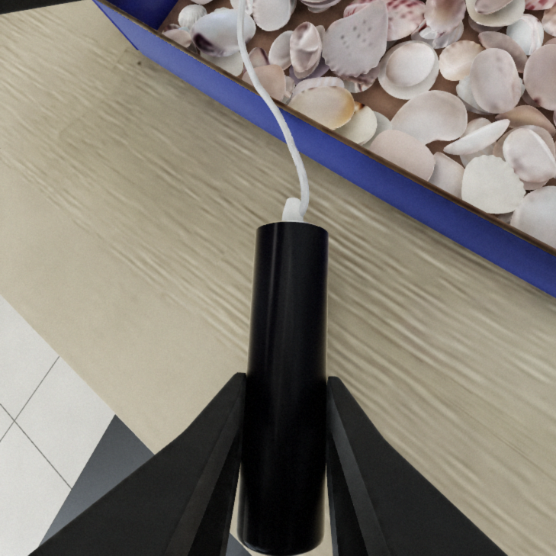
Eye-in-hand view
1. L/R offset to the pale clam shell at <527, 143> from the tips?
right by 0.092 metres
2. Operator question: is the cardboard box at <539, 261> on the right of the gripper?
yes
3. From the fingertips, how far forward (along the gripper axis) is the pale clam shell at <527, 143>?
~0.068 metres
4. wrist view, fingers at the cardboard box at <539, 261>, up or down?
up
